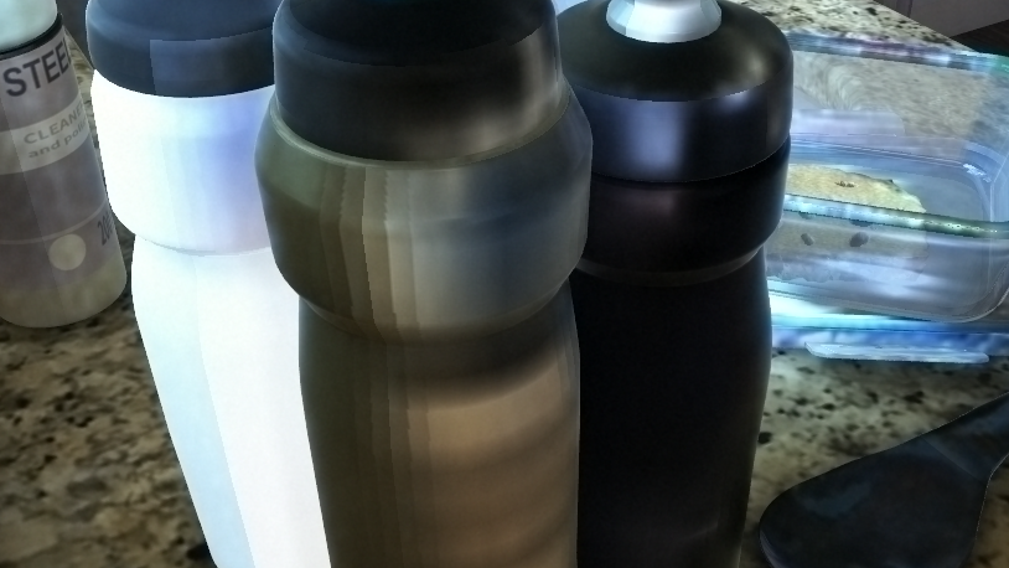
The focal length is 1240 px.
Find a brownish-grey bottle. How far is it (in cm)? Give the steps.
Location: (427, 360)
Endpoints: (298, 367), (580, 367)
Span in pixels = 580 - 298 = 282 px
Real span ≈ 6.7 cm
Distance from the camera = focal length · real span / span in pixels = 1240 · 6.7 / 282 = 29.5 cm
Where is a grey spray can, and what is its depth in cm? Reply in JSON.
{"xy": [63, 261], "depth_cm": 54.3}
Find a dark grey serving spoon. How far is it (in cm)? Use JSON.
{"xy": [900, 553], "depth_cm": 44.3}
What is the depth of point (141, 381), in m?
0.53
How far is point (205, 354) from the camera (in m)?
0.36
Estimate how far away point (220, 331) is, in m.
0.35
